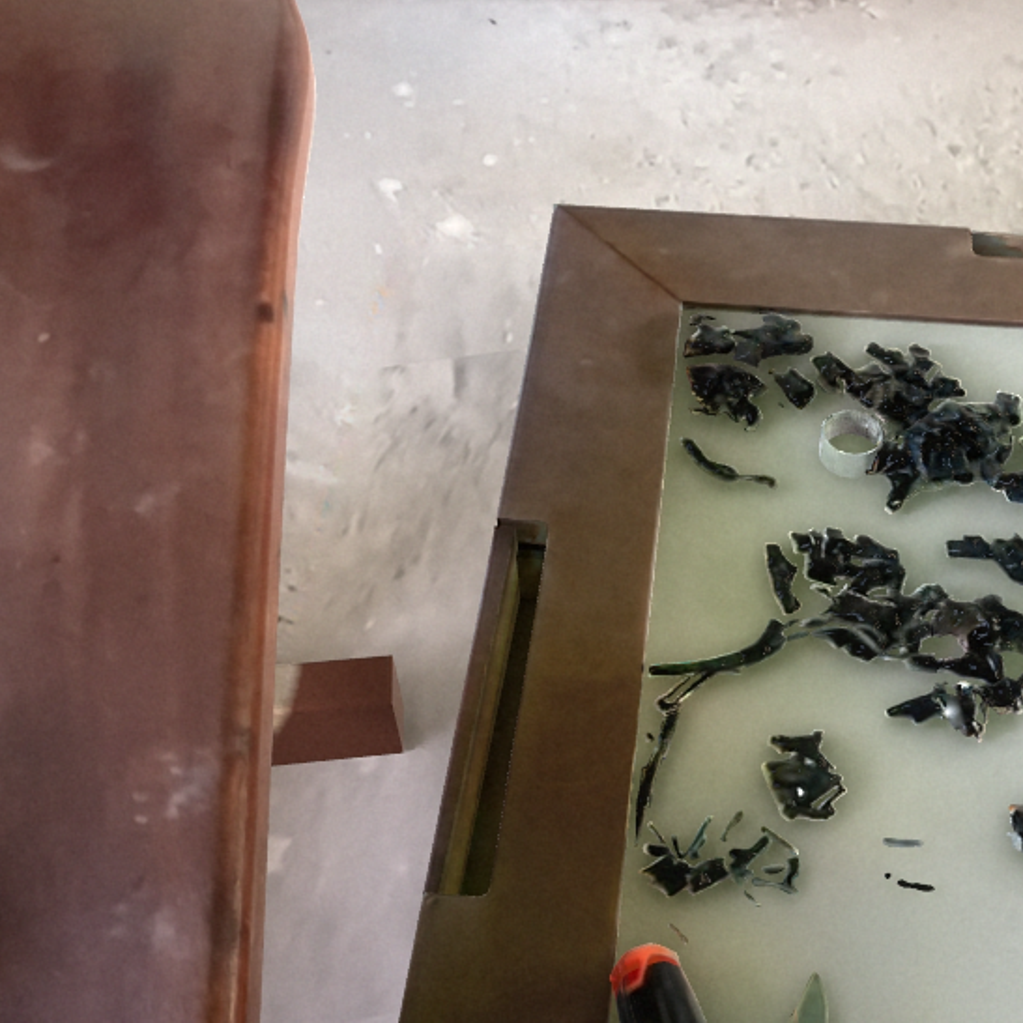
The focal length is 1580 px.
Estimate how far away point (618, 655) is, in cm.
81.1
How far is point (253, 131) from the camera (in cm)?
91.8
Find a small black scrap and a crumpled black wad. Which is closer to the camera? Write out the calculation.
Small black scrap: at (792, 797), depth: about 74.9 cm
Crumpled black wad: at (950, 453), depth: about 89.2 cm
Comparison: 74.9 < 89.2
Closer: small black scrap
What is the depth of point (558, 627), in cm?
82.3
